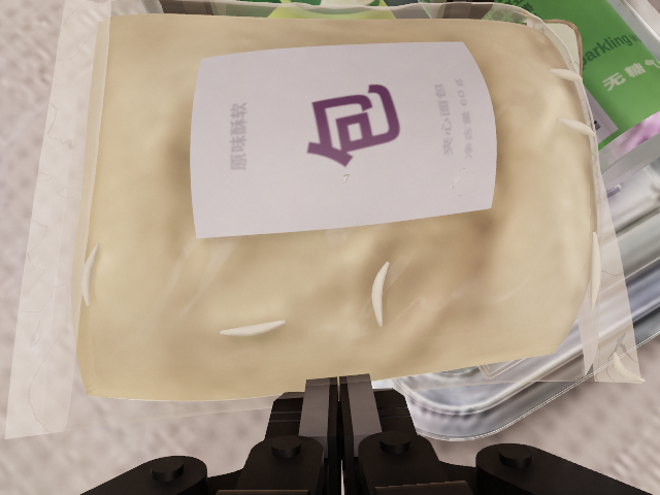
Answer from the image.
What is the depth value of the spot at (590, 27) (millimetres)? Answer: 243 millimetres
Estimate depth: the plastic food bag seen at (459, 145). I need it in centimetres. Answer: 14.1 centimetres
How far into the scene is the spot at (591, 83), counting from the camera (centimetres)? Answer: 23.8 centimetres
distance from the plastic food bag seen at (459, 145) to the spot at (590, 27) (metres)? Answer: 0.133 metres
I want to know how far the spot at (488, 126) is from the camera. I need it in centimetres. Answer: 14.3 centimetres
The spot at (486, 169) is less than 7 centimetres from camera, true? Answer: no
